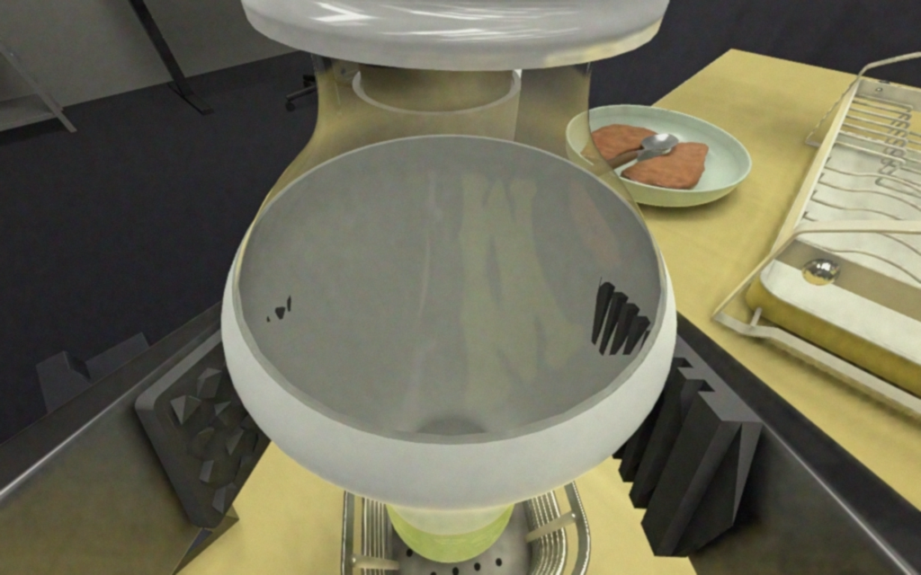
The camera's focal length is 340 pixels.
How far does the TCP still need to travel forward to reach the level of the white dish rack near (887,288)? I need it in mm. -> 125
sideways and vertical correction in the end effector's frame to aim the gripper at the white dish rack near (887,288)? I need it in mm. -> 251 to the right, 52 down
